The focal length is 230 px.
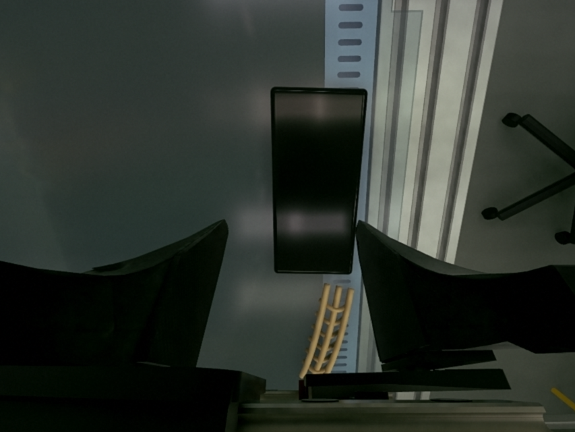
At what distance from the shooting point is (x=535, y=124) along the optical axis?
0.75m

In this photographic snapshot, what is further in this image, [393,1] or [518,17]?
[518,17]

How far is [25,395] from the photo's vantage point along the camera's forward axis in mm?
27

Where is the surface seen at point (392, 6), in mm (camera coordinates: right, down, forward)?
(78, -153, 165)

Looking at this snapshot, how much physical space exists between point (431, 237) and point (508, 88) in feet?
3.41

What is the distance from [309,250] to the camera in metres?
0.21

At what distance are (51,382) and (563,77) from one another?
1.40 metres

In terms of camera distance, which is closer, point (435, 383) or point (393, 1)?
point (435, 383)

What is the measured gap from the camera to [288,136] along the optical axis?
183 mm

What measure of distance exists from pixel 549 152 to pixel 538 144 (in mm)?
61

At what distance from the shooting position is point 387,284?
0.10m

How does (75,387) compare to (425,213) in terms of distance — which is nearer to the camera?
(75,387)

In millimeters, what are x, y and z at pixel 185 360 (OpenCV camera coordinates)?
(-42, 61, 102)

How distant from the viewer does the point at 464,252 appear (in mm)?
1002

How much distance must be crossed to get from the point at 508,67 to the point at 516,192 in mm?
484

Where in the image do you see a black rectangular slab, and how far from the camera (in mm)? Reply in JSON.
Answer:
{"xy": [305, 194], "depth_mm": 195}

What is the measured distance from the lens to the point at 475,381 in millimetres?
64

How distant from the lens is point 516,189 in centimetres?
90.6
